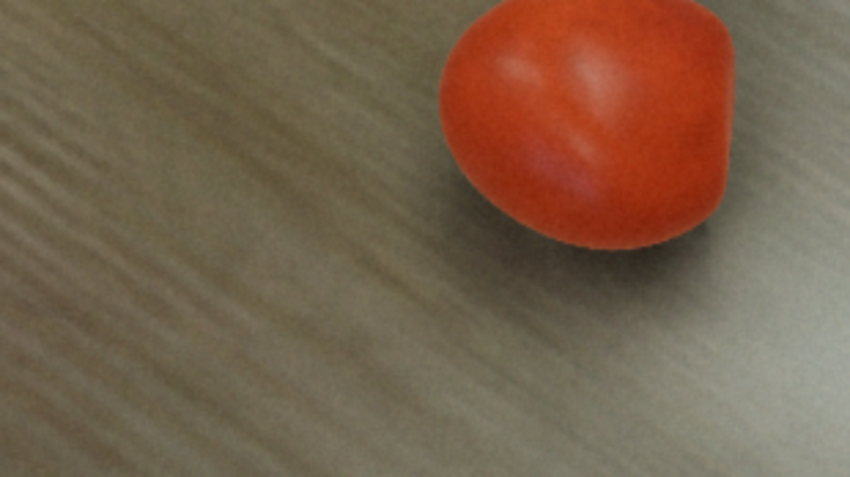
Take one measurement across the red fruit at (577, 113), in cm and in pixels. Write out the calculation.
Real span ≈ 4.0 cm
Opposite edges: (438, 113), (734, 113)
Span in the image = 734 - 438 = 296 px
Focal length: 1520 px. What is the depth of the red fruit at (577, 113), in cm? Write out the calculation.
Depth = focal length × real span / span in the image = 1520 × 4.0 / 296 = 20.5 cm
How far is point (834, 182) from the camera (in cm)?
22.7
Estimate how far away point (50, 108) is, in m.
0.239
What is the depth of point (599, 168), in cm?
19.2
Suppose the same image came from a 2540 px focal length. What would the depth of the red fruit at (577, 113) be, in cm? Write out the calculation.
Depth = focal length × real span / span in the image = 2540 × 4.0 / 296 = 34.3 cm
